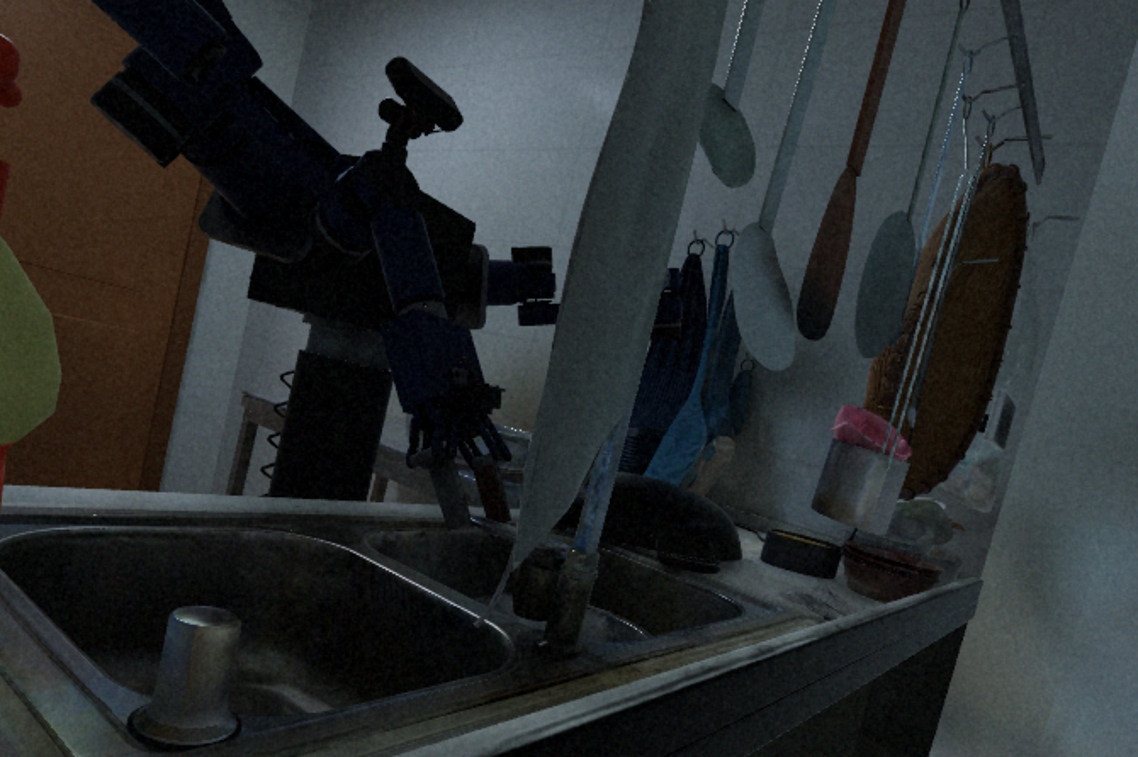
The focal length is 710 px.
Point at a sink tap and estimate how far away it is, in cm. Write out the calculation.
Location: (554, 605)
Edges: (511, 591), (587, 607)
Size in the image = sqrt((587 - 511)^2 + (607 - 591)^2) = 78 px
Physical size ≈ 6.4 cm
Depth = focal length * physical size / size in the image = 710 * 6.4 / 78 = 58.3 cm
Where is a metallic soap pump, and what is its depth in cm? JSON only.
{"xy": [187, 686], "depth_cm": 32.7}
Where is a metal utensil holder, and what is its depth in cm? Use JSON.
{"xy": [860, 504], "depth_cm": 78.4}
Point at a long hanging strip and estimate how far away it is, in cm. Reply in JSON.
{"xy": [607, 296], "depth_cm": 31.4}
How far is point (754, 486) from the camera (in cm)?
177.9
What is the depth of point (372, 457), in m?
1.248
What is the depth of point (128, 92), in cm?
76.2
